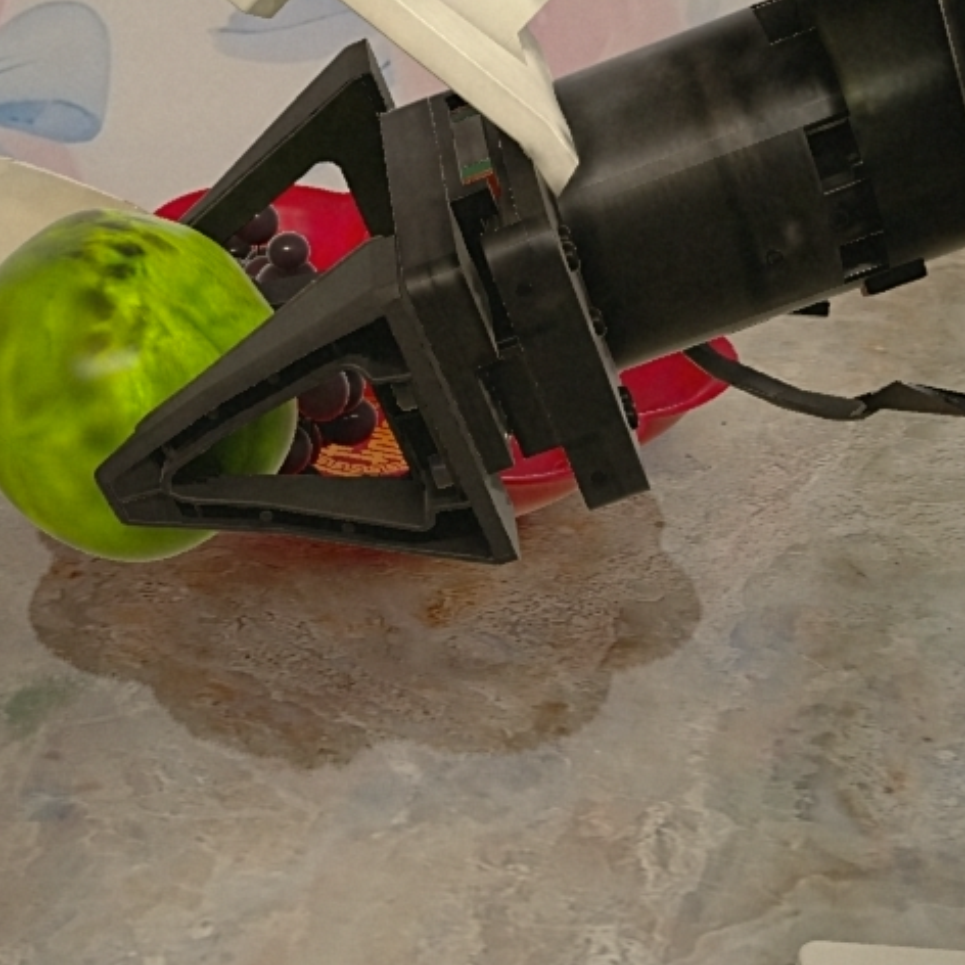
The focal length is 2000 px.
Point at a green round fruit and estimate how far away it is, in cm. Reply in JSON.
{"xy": [74, 299], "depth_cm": 39.1}
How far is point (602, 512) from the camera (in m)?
0.692
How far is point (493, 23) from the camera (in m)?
0.374
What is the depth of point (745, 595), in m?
0.649
